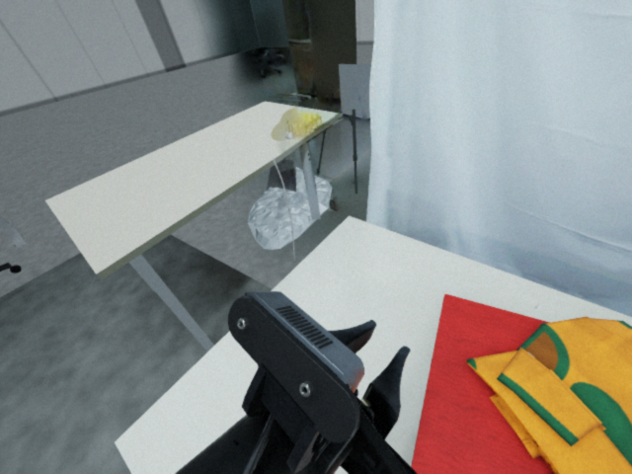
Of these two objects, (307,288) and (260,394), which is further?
(307,288)

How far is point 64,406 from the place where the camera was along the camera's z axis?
132.0cm

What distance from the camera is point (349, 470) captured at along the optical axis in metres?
0.173

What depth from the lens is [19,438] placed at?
124.2 centimetres

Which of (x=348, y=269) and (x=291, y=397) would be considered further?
(x=348, y=269)

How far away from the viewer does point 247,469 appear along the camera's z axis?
119 mm

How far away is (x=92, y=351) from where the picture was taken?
152.5 centimetres

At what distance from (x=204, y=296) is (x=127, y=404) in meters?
0.604

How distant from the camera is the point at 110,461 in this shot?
112.1 centimetres

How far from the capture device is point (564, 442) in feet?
1.066

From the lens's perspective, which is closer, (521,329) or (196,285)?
(521,329)

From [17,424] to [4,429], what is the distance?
5.0 centimetres

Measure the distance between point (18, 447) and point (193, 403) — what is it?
136.9 centimetres

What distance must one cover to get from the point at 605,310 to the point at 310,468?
0.737 metres

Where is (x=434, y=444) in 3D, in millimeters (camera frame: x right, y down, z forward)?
(165, 292, 365)

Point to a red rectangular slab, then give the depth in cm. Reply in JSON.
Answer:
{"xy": [470, 447], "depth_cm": 35.7}

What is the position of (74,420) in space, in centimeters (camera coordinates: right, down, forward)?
(-107.6, 83.7, 126.5)

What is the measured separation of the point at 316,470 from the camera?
139 mm
